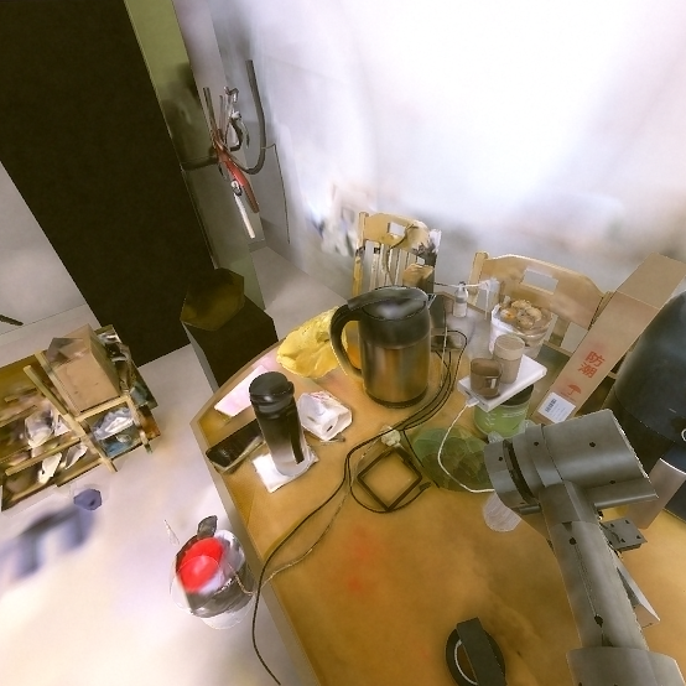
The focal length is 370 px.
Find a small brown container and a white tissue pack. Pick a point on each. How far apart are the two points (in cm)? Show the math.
Small brown container: at (486, 385), depth ~ 61.5 cm
White tissue pack: at (323, 422), depth ~ 74.6 cm
Offset across the image ~ 29.3 cm
Depth offset = 74.6 - 61.5 = 13.1 cm
Distance = sqrt(offset across the image**2 + depth offset**2) = sqrt(29.3**2 + 13.1**2) = 32.1 cm
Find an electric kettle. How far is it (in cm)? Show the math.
Position in the image: (383, 336)
Edge pixels: (330, 340), (430, 349)
Size in pixels = sqrt((430 - 330)**2 + (349 - 340)**2) = 100 px
True size ~ 20.7 cm
Distance = focal length * true size / size in pixels = 370 * 20.7 / 100 = 76.6 cm
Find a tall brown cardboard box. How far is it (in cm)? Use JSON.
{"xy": [617, 336], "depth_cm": 51.4}
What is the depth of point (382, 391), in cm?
79.1
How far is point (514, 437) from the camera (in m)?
0.30
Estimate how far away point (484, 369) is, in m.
0.65
